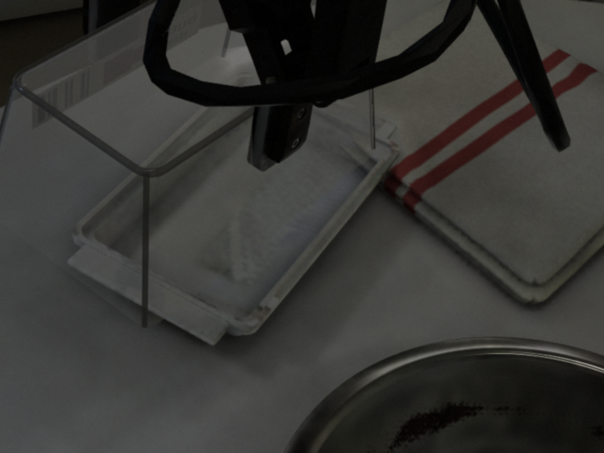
Depth reading at the surface at x=457, y=442? Use a full sentence. Along the camera's viewing axis, the surface at x=457, y=442 is 49.6 cm out.
Looking at this photo, what's the depth of the surface at x=565, y=65? Use a full sentence. Seen from the camera, the surface at x=565, y=65 lies at a depth of 70.0 cm.
what is distance of the surface at x=159, y=441 to the camera
Tell me briefly. The surface at x=159, y=441 is at a depth of 52.3 cm.
closer to camera: the surface at x=598, y=19 or the surface at x=211, y=362? Use a full sentence. Of the surface at x=598, y=19 and the surface at x=211, y=362, the camera is closer to the surface at x=211, y=362.
Give the depth of the surface at x=381, y=112 relative to the camera. Use a full sentence. In this image, the depth of the surface at x=381, y=112 is roughly 66.7 cm.
